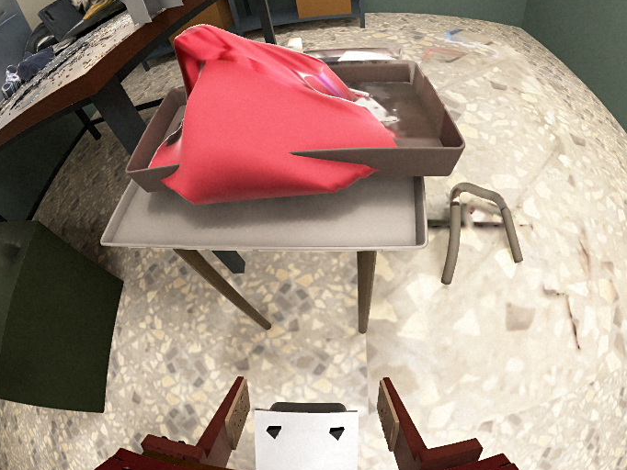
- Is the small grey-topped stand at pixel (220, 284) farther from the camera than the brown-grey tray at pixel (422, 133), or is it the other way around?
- The small grey-topped stand.
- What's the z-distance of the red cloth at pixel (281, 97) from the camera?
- 24.0 cm.
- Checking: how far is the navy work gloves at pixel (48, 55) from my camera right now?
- 51.5 cm.
